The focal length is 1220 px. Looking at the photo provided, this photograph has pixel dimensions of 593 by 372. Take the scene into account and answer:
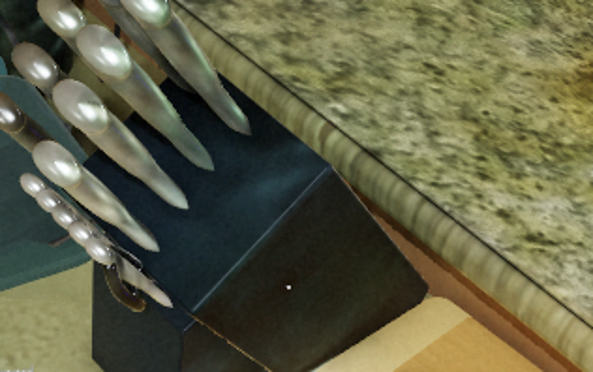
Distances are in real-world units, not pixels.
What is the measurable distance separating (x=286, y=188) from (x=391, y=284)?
6.59 inches

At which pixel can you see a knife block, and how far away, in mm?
(175, 194), 687 mm

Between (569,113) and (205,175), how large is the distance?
338 mm

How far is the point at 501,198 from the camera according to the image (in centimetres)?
83.3

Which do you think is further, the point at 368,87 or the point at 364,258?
the point at 368,87

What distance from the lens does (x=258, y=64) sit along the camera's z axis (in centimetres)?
91.4

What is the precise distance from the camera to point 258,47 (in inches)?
36.59

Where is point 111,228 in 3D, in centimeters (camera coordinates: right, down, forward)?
(-10.5, 2.4, 70.9)

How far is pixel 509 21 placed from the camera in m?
1.00

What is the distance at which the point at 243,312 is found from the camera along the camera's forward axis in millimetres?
706

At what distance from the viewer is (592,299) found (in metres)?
0.77

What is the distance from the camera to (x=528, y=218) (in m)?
0.82

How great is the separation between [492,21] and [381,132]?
18.6 cm

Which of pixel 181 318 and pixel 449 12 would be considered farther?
pixel 449 12

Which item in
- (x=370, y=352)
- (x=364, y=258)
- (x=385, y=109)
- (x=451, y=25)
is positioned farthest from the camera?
(x=451, y=25)

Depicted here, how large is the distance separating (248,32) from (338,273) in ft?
0.85

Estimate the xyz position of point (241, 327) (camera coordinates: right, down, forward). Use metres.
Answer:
(-0.032, 0.083, 0.714)

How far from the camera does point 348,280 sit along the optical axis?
0.77 m
